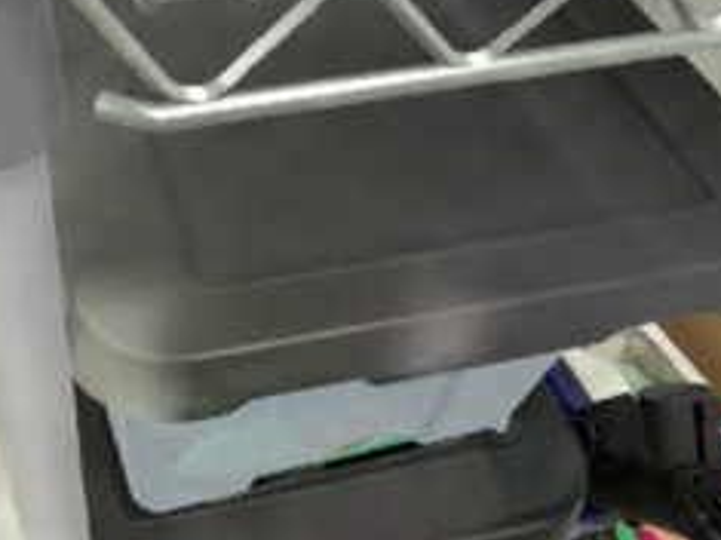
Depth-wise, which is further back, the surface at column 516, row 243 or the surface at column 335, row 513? The surface at column 335, row 513 sits farther back.
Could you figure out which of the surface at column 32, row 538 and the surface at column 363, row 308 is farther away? The surface at column 363, row 308.
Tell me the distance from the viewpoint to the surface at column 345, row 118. About 53.6 cm from the camera.
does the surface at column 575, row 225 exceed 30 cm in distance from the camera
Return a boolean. true
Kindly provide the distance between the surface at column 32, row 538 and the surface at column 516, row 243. Around 29.8 cm, point to point.
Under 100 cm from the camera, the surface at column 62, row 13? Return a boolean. true
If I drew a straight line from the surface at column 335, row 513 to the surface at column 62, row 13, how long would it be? The distance is about 41.0 cm.
